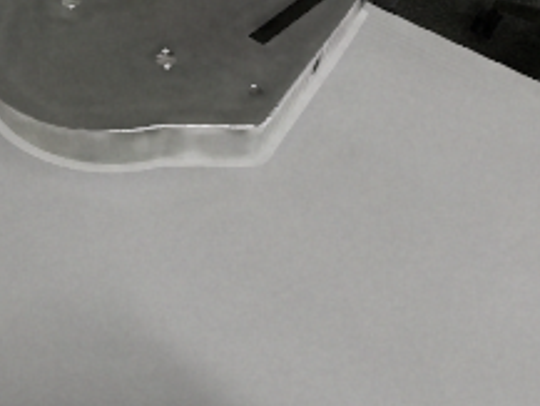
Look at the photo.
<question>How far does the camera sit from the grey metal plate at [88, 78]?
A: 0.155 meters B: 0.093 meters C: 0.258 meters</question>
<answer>C: 0.258 meters</answer>
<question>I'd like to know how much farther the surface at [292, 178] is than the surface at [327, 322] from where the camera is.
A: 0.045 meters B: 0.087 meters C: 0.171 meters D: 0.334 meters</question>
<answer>A: 0.045 meters</answer>
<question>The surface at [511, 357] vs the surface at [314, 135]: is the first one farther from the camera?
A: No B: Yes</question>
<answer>A: No</answer>
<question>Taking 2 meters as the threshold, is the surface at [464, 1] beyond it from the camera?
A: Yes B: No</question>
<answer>B: No</answer>
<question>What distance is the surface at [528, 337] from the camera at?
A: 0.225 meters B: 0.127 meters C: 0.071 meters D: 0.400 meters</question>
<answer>A: 0.225 meters</answer>
